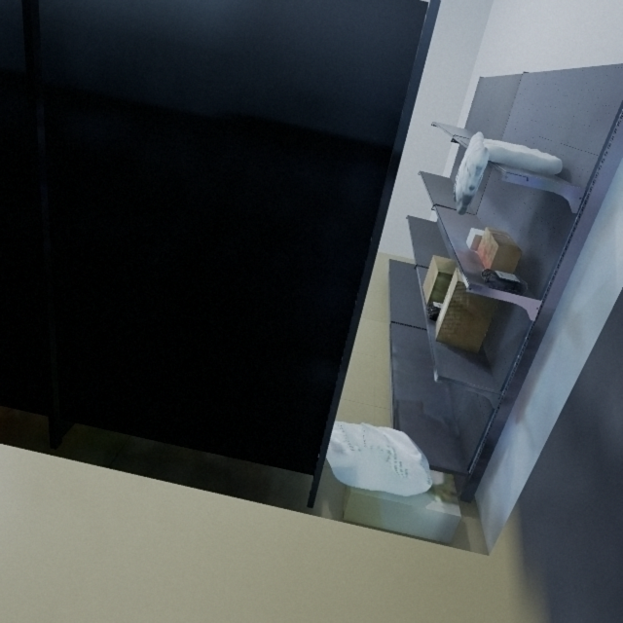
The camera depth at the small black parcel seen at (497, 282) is 198 centimetres.
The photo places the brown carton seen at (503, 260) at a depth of 213 centimetres.
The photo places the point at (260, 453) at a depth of 216 centimetres.
